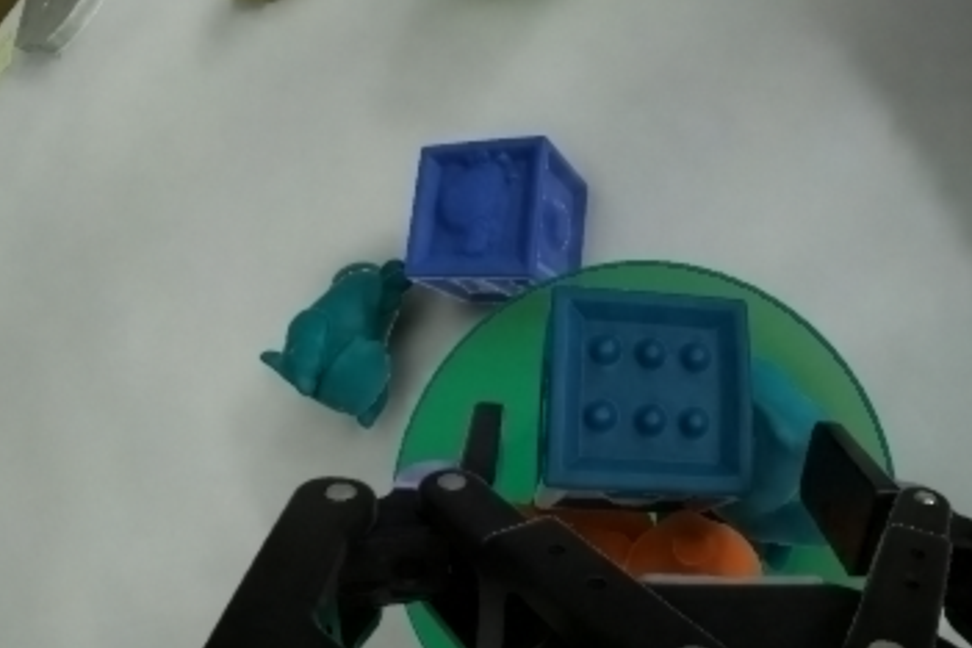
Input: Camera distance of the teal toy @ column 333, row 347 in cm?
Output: 28 centimeters
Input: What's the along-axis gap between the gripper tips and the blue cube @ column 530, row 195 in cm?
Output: 9 centimeters
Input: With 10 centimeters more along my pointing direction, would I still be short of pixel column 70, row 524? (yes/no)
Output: yes
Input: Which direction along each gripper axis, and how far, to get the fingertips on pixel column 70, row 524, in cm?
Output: left by 36 centimeters, down by 17 centimeters, forward by 19 centimeters
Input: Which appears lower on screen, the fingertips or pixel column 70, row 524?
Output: pixel column 70, row 524
